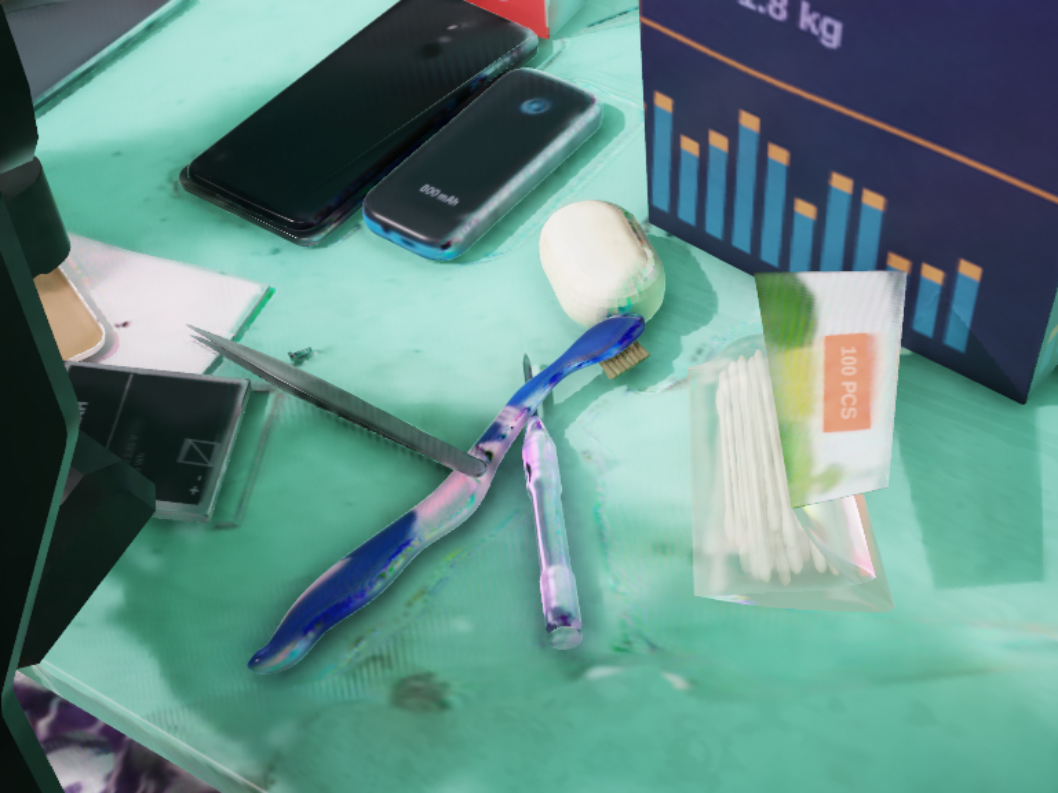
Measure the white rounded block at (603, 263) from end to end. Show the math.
Actual size ≈ 4.1 cm
Opposite edges: (553, 289), (650, 241)
Size in pixels = √((650 - 553)² + (289 - 241)²) = 108 px
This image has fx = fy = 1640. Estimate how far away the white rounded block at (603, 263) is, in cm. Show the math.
Distance from the camera = focal length · actual size / size in pixels = 1640 · 4.1 / 108 = 62.3 cm
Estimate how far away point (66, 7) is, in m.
0.77
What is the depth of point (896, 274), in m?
0.57
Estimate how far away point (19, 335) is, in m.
0.13
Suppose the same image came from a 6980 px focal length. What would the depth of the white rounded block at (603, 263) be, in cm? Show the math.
Distance from the camera = focal length · actual size / size in pixels = 6980 · 4.1 / 108 = 265.0 cm
